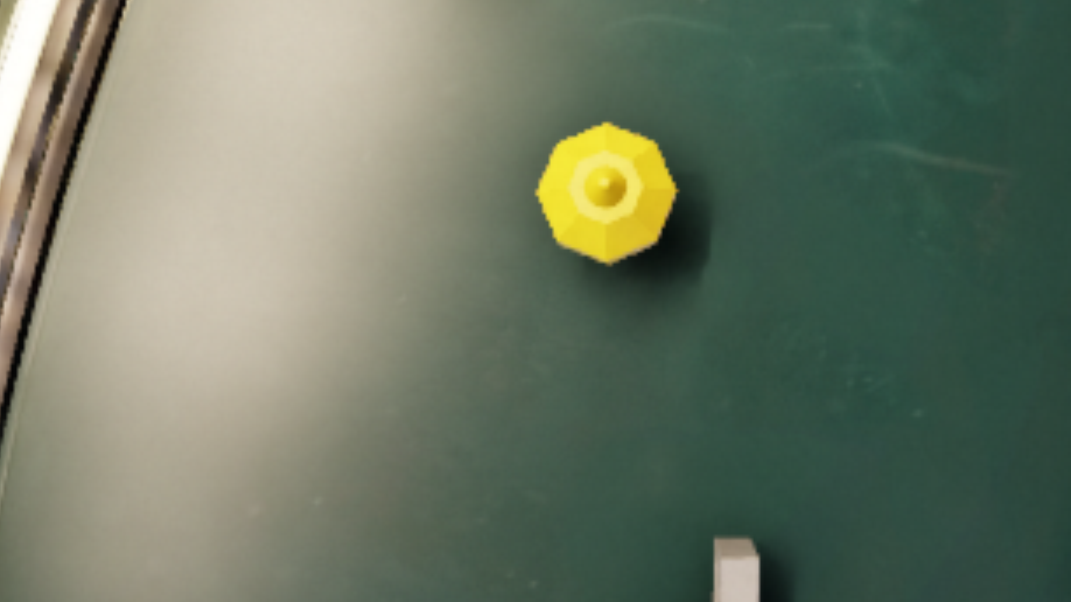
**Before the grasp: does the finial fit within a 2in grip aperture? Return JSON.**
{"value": true}

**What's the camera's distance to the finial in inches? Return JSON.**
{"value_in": 8.5}

